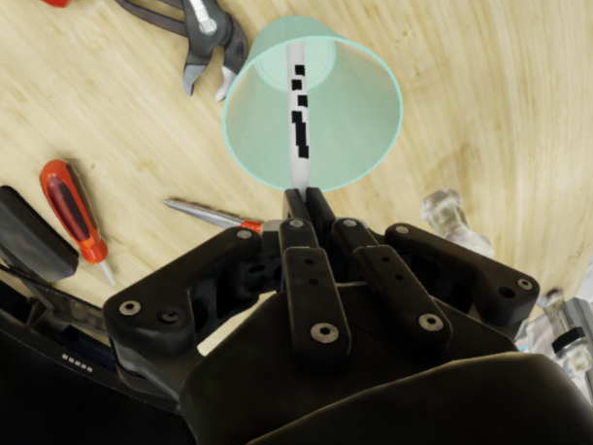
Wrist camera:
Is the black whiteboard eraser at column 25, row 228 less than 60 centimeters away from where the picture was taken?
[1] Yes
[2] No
[1] Yes
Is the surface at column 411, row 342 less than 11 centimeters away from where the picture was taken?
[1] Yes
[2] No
[1] Yes
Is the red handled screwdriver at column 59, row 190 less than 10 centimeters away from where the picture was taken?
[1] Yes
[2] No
[2] No
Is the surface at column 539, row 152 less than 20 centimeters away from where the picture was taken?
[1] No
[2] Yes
[1] No
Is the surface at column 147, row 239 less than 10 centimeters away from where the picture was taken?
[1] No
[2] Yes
[1] No
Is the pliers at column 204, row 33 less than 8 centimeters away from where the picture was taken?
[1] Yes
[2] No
[2] No
